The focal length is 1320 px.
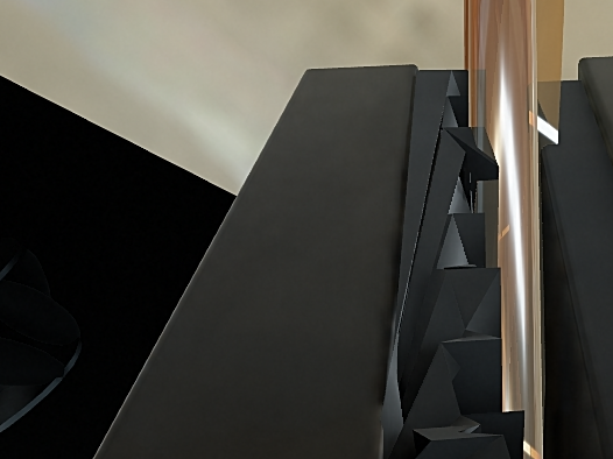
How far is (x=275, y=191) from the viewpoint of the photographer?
56 millimetres

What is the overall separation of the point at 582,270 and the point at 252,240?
1.2 centimetres

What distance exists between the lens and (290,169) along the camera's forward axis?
59 mm

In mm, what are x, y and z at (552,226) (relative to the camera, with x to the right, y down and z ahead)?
(10, 0, 54)

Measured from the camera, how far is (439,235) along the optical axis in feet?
0.169

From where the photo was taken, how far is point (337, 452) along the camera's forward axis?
0.114 feet

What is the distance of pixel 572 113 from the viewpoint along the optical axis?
0.067 m

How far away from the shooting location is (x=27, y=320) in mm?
830

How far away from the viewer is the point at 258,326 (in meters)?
0.043

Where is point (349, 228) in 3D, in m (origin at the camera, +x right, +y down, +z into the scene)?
(0.002, 0.000, 0.051)

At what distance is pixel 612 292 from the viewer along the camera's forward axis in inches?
1.79

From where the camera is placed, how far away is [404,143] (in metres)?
0.061

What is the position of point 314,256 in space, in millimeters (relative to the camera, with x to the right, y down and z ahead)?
(0, 1, 48)
